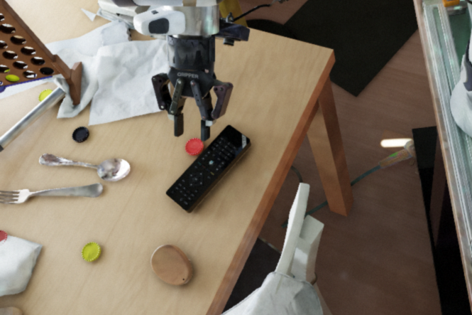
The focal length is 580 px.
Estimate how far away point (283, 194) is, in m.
1.750
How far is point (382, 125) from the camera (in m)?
1.793
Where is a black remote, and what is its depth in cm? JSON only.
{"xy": [202, 183], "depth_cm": 94.8}
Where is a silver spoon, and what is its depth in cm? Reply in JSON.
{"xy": [111, 168], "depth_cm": 102.6}
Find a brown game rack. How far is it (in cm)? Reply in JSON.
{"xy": [18, 50], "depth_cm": 101.8}
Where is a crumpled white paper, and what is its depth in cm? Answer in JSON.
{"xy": [93, 84], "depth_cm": 111.0}
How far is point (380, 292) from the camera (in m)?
1.560
